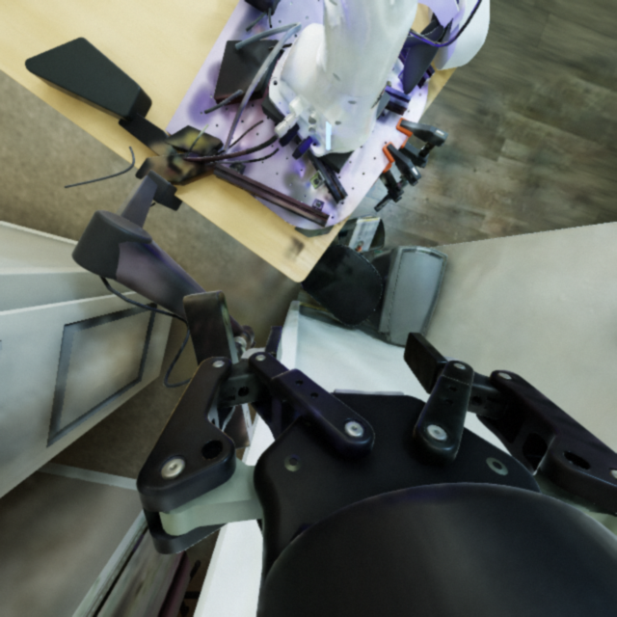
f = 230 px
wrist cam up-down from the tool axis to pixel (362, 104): 26 cm up
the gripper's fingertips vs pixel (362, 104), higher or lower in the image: lower
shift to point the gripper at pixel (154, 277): 19 cm left; 2 cm up
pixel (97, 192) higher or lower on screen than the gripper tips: higher
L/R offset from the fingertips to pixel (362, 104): 7 cm right
